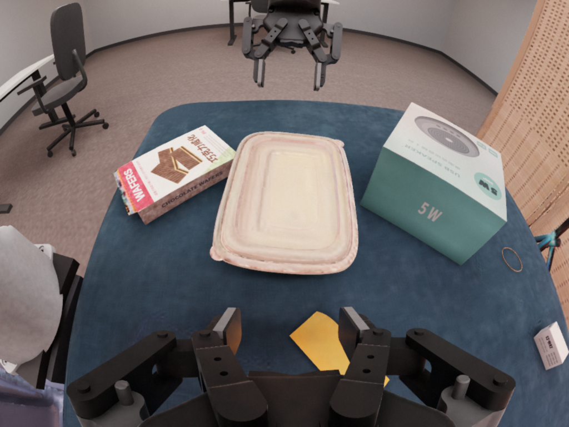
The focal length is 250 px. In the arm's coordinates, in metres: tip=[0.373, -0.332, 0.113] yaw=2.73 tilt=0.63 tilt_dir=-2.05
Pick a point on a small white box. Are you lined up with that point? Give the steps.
Small white box: at (539, 339)
Where the gripper would land, going straight down: (283, 343)
Error right in the picture ≈ 0.348 m
Error up in the picture ≈ -0.057 m
Picture right, in the arm's axes = (cos(yaw), sin(yaw)) = (cos(2.73), sin(2.73)) = (-0.916, 0.400)
Picture up, in the arm's axes = (-sin(yaw), cos(yaw)) = (-0.400, -0.916)
Move = error right * picture right + error up * picture up = 0.348 * (-0.916, 0.400) + (-0.057) * (-0.400, -0.916) = (-0.296, 0.191) m
Goal = tip + move = (0.373, -0.332) + (-0.296, 0.191) = (0.077, -0.141) m
Length of the move = sqrt((-0.296)^2 + 0.191^2) = 0.352 m
Lined up (within 0.02 m)? 0.352 >= 0.02, so no
